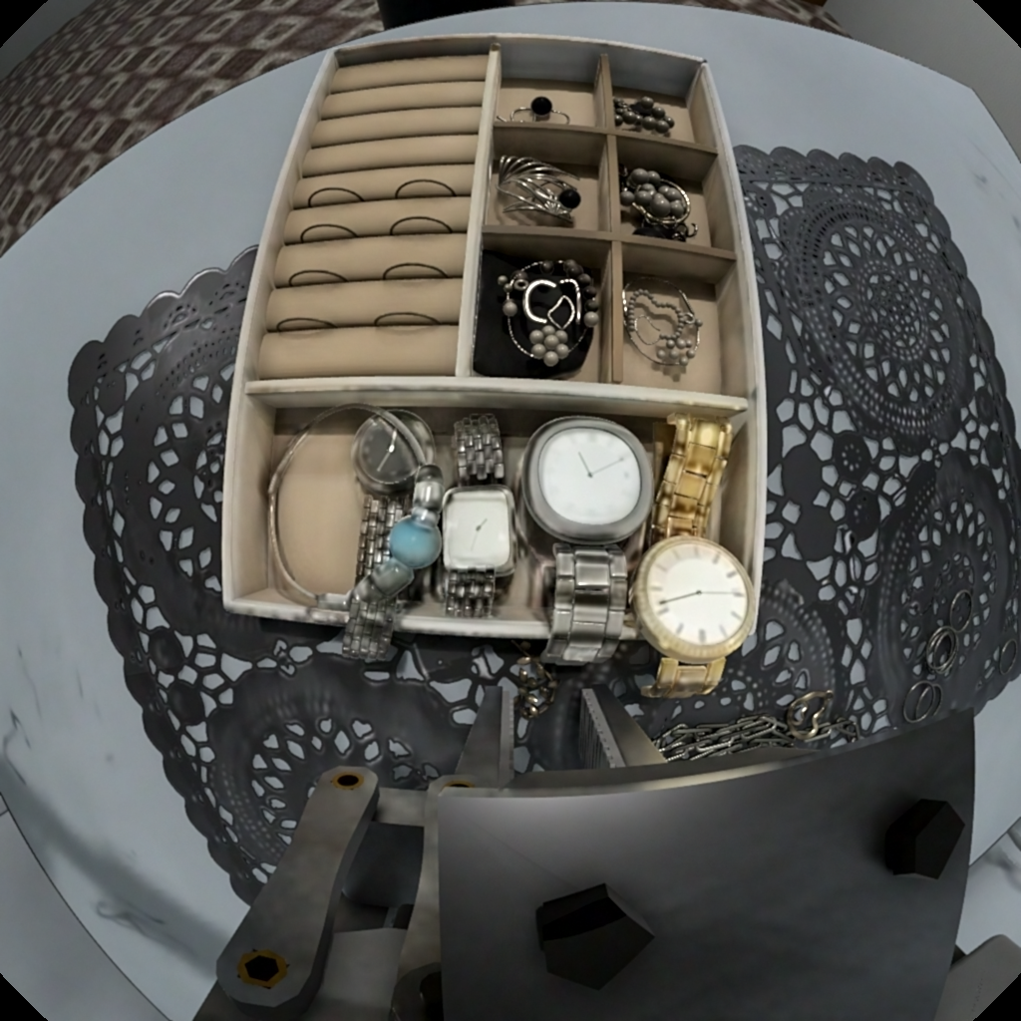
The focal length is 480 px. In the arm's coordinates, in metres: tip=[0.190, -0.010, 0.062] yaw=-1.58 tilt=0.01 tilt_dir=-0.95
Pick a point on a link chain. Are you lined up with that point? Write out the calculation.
Link chain: pixel (742, 725)
Where the gripper would land: (543, 702)
Error right in the image ~ 0.072 m
Error up in the image ~ -0.014 m
Image right, in the arm's axes = (cos(yaw), sin(yaw)) = (cos(-1.58), sin(-1.58)) = (-0.009, -1.000)
Image up, in the arm's axes = (-sin(yaw), cos(yaw)) = (1.000, -0.009)
Move = error right * image right + error up * image up = 0.072 * (-0.009, -1.000) + (-0.014) * (1.000, -0.009) = (-0.015, -0.072) m
Target = tip + move = (0.190, -0.010) + (-0.015, -0.072) = (0.175, -0.082) m
Distance to move = sqrt((-0.015)**2 + (-0.072)**2) = 0.074 m
Lined up (within 0.02 m)? 0.074 >= 0.02, so no
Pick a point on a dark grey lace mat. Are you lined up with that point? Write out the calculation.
Dark grey lace mat: pixel (821, 648)
Where the gripper would land: (543, 702)
Error right in the image ~ 0.107 m
Error up in the image ~ 0.010 m
Image right, in the arm's axes = (cos(yaw), sin(yaw)) = (cos(-1.58), sin(-1.58)) = (-0.009, -1.000)
Image up, in the arm's axes = (-sin(yaw), cos(yaw)) = (1.000, -0.009)
Move = error right * image right + error up * image up = 0.107 * (-0.009, -1.000) + 0.010 * (1.000, -0.009) = (0.009, -0.107) m
Target = tip + move = (0.190, -0.010) + (0.009, -0.107) = (0.199, -0.117) m
Distance to move = sqrt(0.009**2 + (-0.107)**2) = 0.107 m
Lined up (within 0.02 m)? 0.107 >= 0.02, so no
